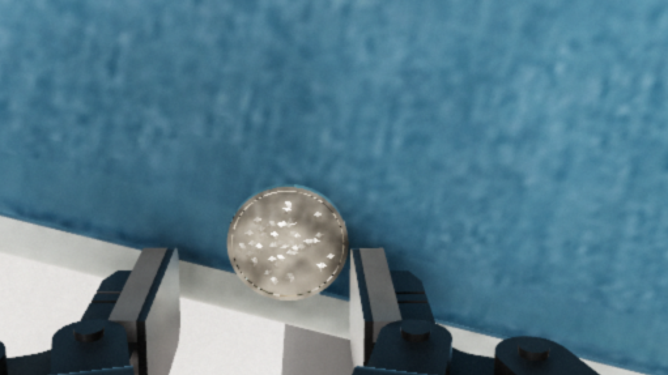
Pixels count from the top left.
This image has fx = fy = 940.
Question: Tell me how far the end effector's fingertips are from point [581, 96]. Measure in inches.
Answer: About 3.1 inches.

Question: Gripper pointing at point [285, 187] with under 0.4 inches of offset from its axis? Yes or no?
Answer: No.

Question: How far in front of the tool tip does point [285, 187] sit along the gripper's axis, ignoring sideways offset (inches)?
Answer: Looks like 0.3 inches.

